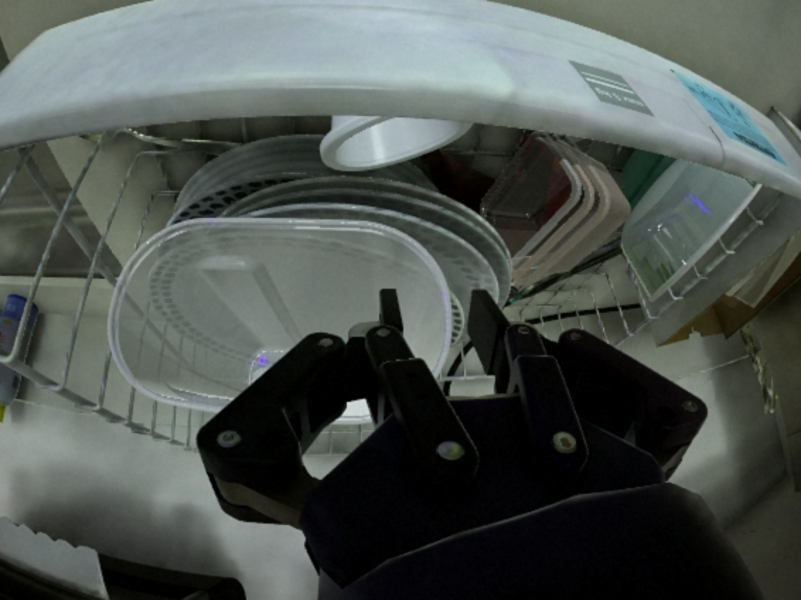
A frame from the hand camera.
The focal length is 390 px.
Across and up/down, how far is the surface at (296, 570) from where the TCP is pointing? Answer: Slide 119 millimetres left and 394 millimetres down.
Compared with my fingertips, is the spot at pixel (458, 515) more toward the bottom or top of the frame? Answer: The spot at pixel (458, 515) is nearer the bottom of the frame than the fingertips.
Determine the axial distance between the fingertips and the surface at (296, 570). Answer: 56 millimetres ahead.
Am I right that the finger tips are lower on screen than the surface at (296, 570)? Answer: No.
